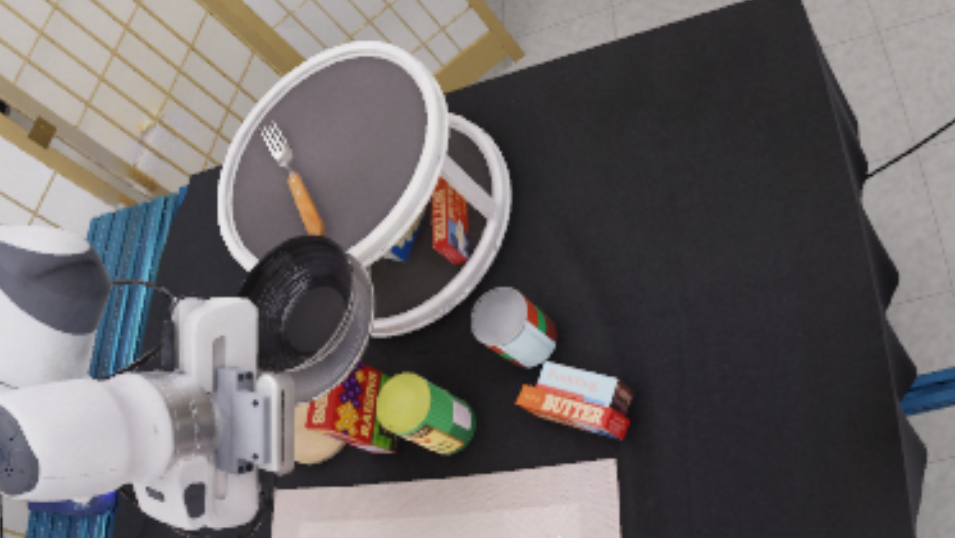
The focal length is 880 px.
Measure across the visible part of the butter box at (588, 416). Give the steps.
Real size ≈ 11.1 cm
Edges: (519, 396), (626, 427)
Apparent size = √((626 − 519)² + (427 − 396)²) = 111 px
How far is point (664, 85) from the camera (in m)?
1.013
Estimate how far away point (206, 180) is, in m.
1.372
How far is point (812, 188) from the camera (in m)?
0.850
